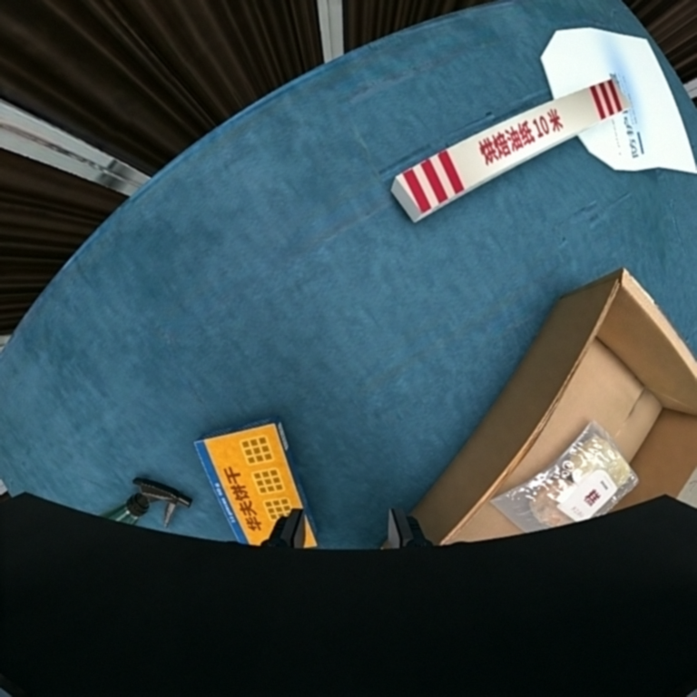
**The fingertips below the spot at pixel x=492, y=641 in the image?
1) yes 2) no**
2) no

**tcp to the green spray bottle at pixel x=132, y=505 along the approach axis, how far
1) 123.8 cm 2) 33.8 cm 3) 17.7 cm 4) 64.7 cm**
3) 17.7 cm

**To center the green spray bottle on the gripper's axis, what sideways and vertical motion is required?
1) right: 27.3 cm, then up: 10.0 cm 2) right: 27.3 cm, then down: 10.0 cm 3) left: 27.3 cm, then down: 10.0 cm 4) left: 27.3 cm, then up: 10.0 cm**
3) left: 27.3 cm, then down: 10.0 cm

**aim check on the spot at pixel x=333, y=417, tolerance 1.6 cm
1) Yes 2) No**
2) No

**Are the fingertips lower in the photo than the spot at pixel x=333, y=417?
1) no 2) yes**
2) yes

